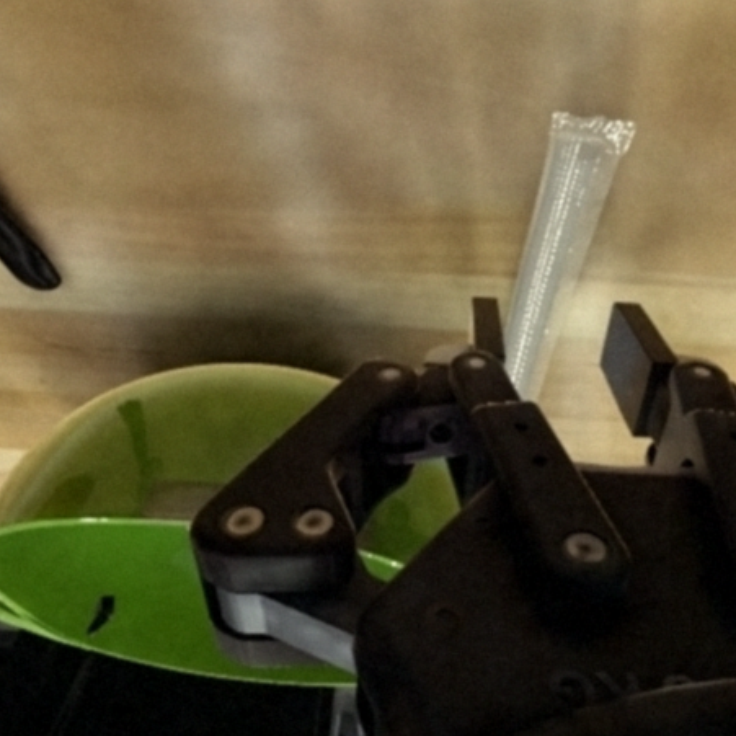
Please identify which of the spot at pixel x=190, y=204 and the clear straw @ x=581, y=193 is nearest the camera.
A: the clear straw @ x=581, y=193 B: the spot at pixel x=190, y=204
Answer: A
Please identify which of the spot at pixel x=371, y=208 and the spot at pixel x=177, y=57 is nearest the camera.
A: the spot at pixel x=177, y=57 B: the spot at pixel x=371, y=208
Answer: A
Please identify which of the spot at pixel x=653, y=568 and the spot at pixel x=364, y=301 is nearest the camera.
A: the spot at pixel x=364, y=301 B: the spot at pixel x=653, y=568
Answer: B
